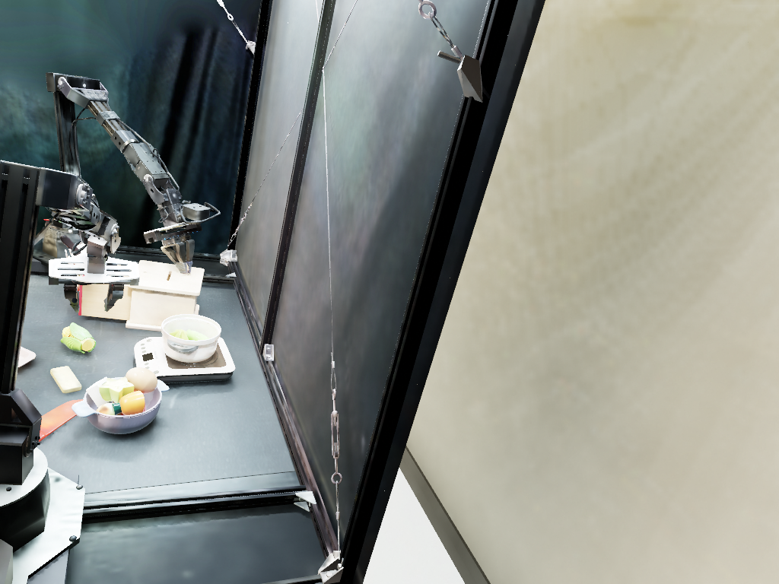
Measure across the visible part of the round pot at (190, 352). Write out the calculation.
Real span ~ 11.0 cm
Opposite edges: (162, 338), (218, 338)
Span in the image = 218 - 162 = 56 px
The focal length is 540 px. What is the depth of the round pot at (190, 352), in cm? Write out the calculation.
Depth = focal length * real span / span in the image = 540 * 11.0 / 56 = 106.1 cm
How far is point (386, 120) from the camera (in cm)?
75.8
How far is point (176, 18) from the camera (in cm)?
141.8
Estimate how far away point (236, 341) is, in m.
1.298
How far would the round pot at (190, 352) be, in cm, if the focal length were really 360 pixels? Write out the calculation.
Depth = focal length * real span / span in the image = 360 * 11.0 / 56 = 70.7 cm
